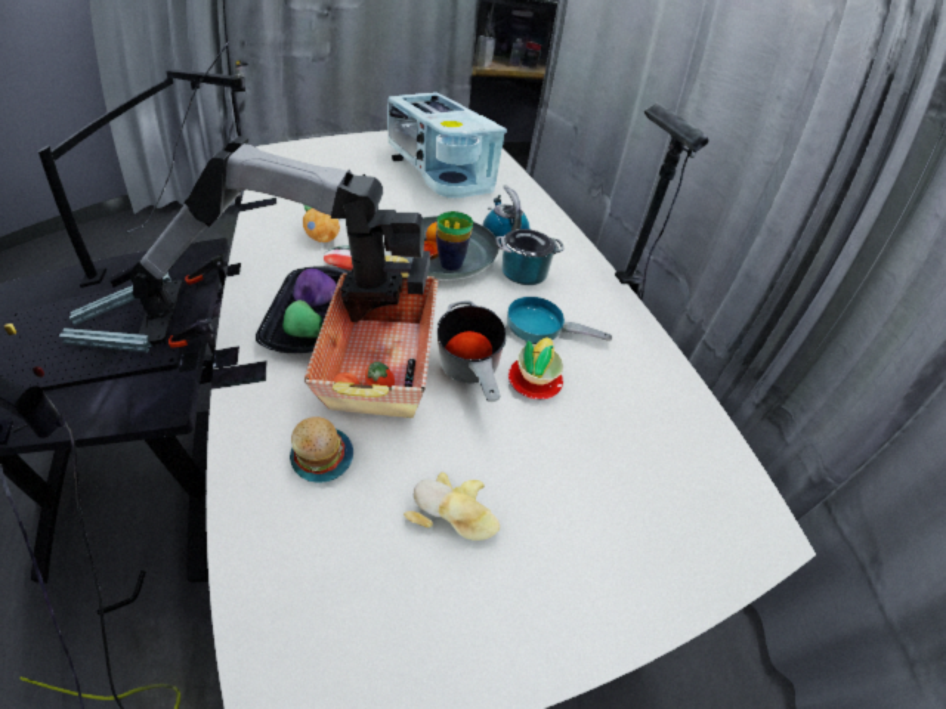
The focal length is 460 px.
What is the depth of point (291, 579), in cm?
52.4
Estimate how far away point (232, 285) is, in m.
0.92
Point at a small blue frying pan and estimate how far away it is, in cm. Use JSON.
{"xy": [535, 324], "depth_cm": 90.7}
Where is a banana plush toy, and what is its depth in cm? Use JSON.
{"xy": [438, 495], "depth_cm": 58.0}
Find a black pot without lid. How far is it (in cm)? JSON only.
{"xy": [489, 324], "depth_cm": 80.3}
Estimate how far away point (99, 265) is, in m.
0.95
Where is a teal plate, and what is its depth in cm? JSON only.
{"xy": [348, 451], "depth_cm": 66.3}
